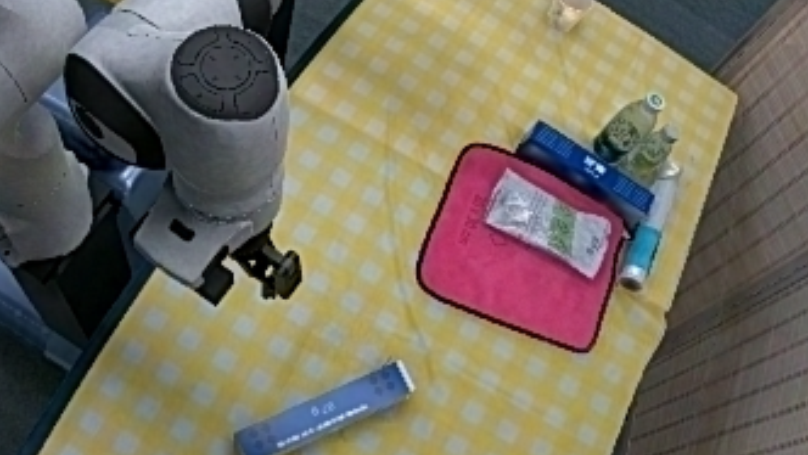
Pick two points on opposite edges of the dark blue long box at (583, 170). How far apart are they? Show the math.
Physical size: about 24.2 cm
Edge pixels: (524, 134), (648, 211)
Size in pixels = sqrt((648 - 524)^2 + (211 - 134)^2) = 146 px
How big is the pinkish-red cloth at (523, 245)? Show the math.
Physical size: about 31.0 cm
Edge pixels: (435, 211), (615, 281)
Size in pixels = sqrt((615 - 435)^2 + (281 - 211)^2) = 193 px
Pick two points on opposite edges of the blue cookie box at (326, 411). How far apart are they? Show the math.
Physical size: about 24.4 cm
Edge pixels: (240, 453), (406, 374)
Size in pixels = sqrt((406 - 240)^2 + (453 - 374)^2) = 184 px
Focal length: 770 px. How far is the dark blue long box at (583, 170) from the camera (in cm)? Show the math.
Depth = focal length * physical size / size in pixels = 770 * 24.2 / 146 = 127.6 cm
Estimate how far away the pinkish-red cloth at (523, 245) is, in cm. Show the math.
Depth = focal length * physical size / size in pixels = 770 * 31.0 / 193 = 123.7 cm
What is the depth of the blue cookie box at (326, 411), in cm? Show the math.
Depth = focal length * physical size / size in pixels = 770 * 24.4 / 184 = 102.1 cm
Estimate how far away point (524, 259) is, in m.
1.20
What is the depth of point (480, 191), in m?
1.21
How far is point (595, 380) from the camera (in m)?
1.17
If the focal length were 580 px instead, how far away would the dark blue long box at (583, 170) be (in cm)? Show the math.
Depth = focal length * physical size / size in pixels = 580 * 24.2 / 146 = 96.1 cm
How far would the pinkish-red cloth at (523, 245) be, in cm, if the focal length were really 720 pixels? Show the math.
Depth = focal length * physical size / size in pixels = 720 * 31.0 / 193 = 115.6 cm
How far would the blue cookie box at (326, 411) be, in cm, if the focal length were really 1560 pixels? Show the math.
Depth = focal length * physical size / size in pixels = 1560 * 24.4 / 184 = 206.9 cm
